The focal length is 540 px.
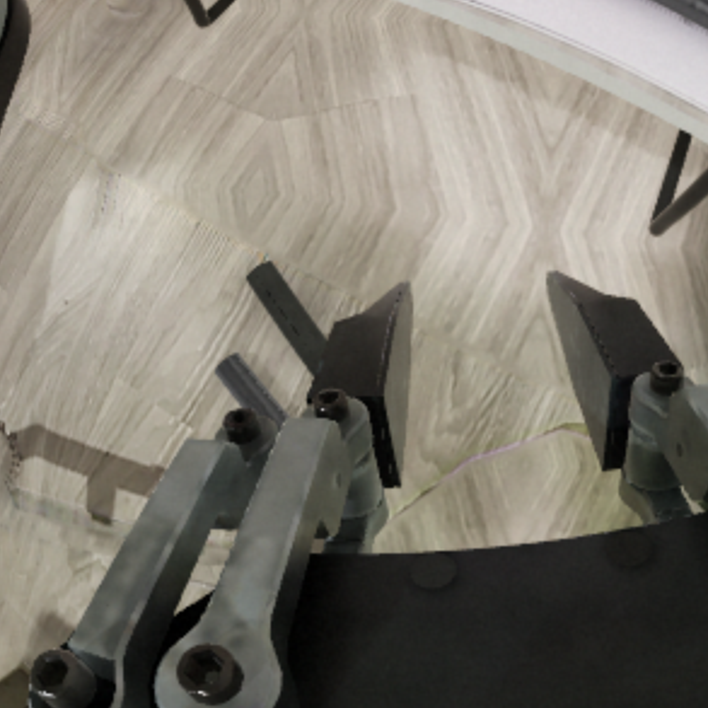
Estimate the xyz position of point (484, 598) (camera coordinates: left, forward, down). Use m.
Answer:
(-0.011, 0.048, 0.024)

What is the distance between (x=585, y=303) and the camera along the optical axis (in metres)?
0.10

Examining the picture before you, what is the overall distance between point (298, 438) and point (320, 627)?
2.3cm

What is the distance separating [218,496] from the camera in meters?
0.06

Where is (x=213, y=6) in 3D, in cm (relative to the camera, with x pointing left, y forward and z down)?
(16.7, 48.3, -35.9)

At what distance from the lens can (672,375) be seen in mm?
66

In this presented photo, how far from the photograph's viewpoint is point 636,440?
2.81 inches

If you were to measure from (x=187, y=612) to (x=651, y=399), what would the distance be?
64 millimetres

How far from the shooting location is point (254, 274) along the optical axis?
44.6 cm

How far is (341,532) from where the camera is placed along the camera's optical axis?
8.0 centimetres

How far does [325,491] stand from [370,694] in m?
0.03

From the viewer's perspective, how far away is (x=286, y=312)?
441 millimetres

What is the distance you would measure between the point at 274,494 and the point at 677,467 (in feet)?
0.16

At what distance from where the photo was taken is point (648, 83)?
0.19 m

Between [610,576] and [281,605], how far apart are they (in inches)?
1.20

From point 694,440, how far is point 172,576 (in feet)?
0.19

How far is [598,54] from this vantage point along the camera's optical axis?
0.646ft

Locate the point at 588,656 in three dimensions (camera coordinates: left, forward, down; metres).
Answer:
(-0.018, 0.039, 0.027)
